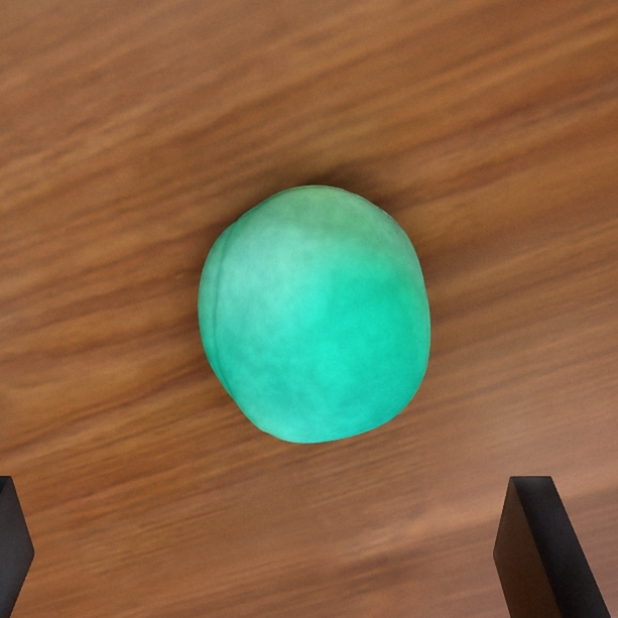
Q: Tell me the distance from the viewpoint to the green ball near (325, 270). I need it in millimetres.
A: 156 millimetres
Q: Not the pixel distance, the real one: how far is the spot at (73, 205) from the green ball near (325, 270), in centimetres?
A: 9.2 centimetres
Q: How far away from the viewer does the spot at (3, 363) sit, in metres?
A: 0.237 metres
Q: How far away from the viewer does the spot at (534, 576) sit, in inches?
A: 4.2 inches
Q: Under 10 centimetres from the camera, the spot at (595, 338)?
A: No
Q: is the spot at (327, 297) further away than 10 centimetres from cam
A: Yes
